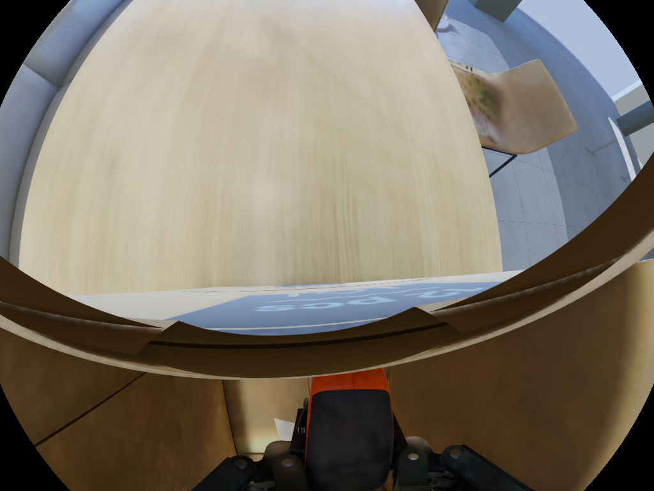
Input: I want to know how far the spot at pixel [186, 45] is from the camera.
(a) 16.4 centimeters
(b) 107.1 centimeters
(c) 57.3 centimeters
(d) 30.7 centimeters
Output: d
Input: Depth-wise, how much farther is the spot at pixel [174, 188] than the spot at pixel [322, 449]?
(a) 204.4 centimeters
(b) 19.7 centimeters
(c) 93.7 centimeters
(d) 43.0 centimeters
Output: b
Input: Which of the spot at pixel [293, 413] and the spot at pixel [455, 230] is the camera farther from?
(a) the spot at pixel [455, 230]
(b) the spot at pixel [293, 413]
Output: a
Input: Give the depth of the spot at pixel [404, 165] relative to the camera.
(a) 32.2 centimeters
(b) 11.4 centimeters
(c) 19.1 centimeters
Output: a
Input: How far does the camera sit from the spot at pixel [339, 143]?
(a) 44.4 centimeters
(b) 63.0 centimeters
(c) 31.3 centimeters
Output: c
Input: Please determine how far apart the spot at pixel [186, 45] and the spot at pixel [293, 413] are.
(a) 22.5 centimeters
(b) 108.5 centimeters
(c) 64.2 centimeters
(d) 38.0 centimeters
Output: c
